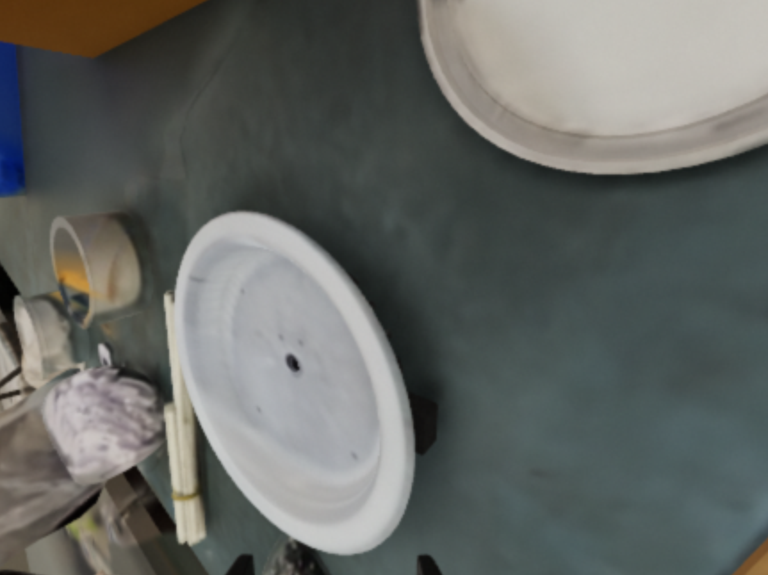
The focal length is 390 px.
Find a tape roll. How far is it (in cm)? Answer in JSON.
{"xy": [102, 285], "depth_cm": 28.4}
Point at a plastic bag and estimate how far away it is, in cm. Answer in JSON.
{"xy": [86, 428], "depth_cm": 31.1}
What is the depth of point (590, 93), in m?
0.106
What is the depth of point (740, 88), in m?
0.089
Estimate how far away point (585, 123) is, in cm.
10.8
